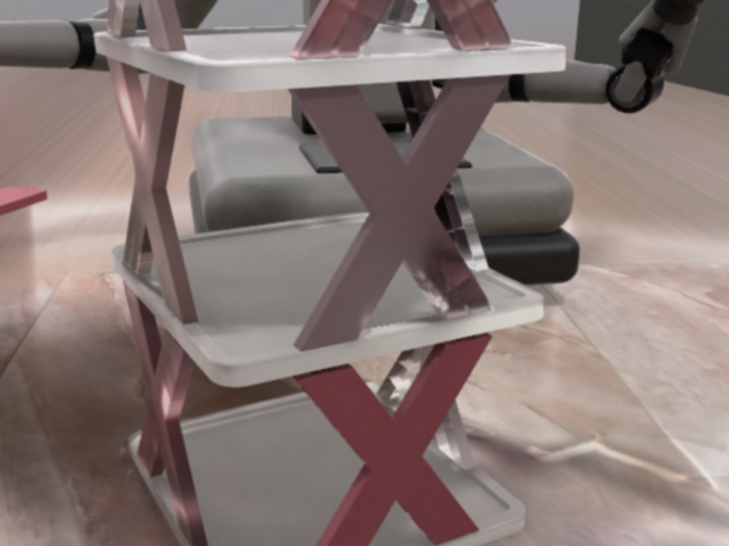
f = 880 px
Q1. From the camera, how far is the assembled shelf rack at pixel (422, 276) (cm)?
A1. It's about 59.5 centimetres away.

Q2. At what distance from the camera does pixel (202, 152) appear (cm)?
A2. 124.2 centimetres.

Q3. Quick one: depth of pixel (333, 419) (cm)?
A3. Depth: 59.2 centimetres.

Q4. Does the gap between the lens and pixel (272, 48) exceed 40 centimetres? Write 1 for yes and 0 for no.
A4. 1

